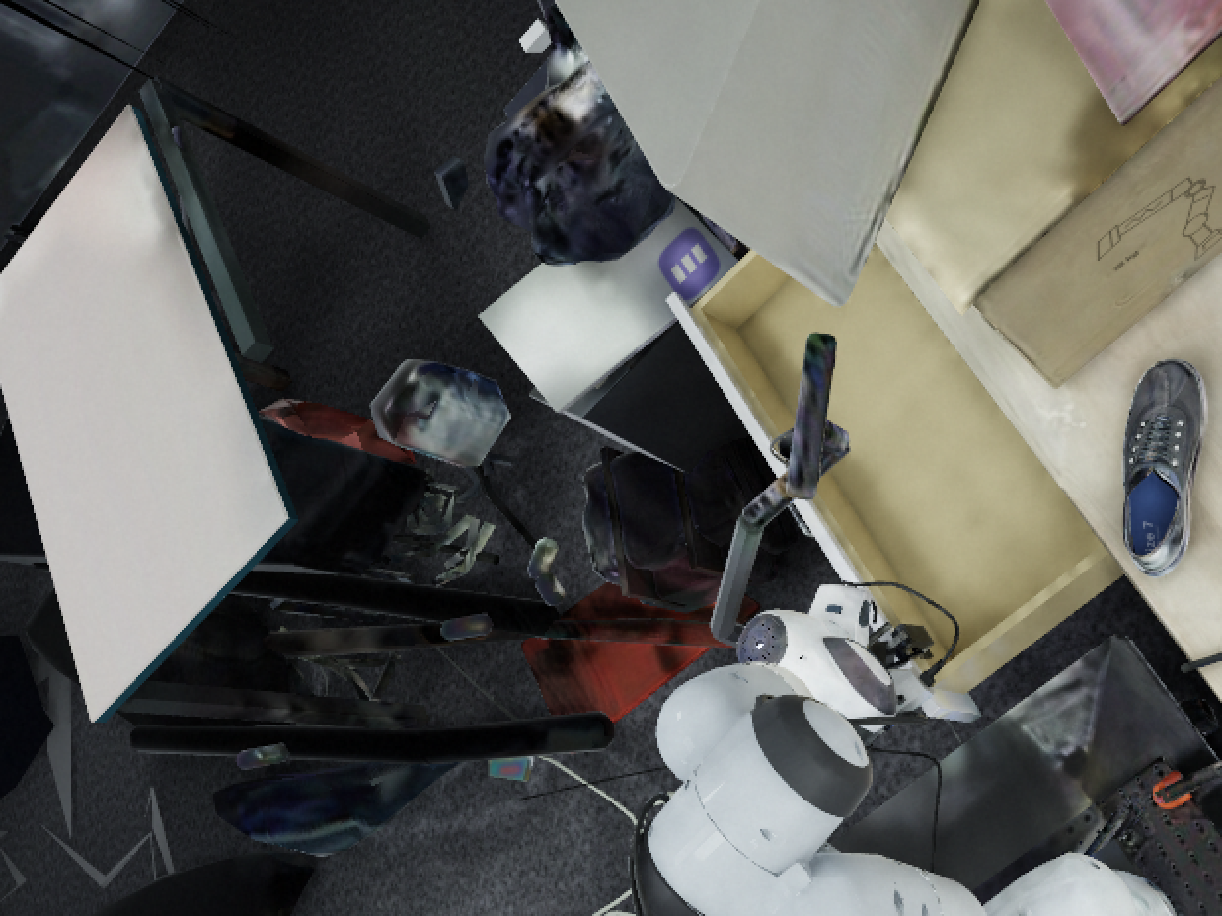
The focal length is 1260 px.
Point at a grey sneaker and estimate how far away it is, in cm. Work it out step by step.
Position in the image: (1165, 494)
Opposite edges: (1143, 573), (1176, 359)
Size in pixels = √((1176 - 1143)² + (573 - 359)²) = 217 px
Actual size ≈ 23.7 cm
Depth = focal length · actual size / size in pixels = 1260 · 23.7 / 217 = 137.6 cm
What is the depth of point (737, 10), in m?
1.025
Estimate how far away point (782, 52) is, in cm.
106.0
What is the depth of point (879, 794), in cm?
247.7
